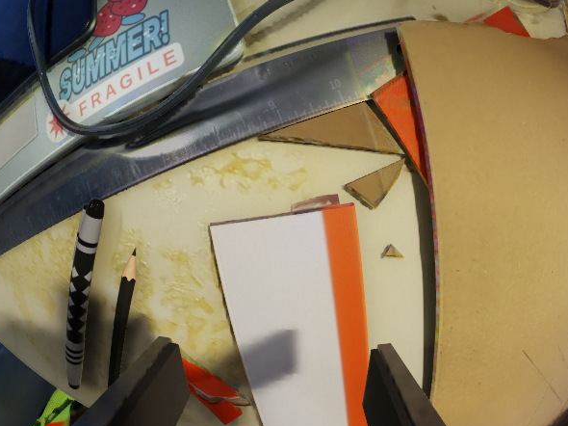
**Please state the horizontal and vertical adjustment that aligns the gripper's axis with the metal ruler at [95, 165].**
3.4 inches to the left and 2.6 inches up

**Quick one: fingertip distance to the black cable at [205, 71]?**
around 4.0 inches

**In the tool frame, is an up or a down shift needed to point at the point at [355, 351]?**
down

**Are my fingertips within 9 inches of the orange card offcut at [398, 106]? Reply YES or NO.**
YES

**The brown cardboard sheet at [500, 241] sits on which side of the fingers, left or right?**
right

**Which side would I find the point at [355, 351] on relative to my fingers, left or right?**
right

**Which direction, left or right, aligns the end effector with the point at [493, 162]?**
right

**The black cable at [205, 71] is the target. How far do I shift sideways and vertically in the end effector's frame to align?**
1.0 inches to the left and 3.8 inches up

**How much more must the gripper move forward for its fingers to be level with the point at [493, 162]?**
around 1.4 inches

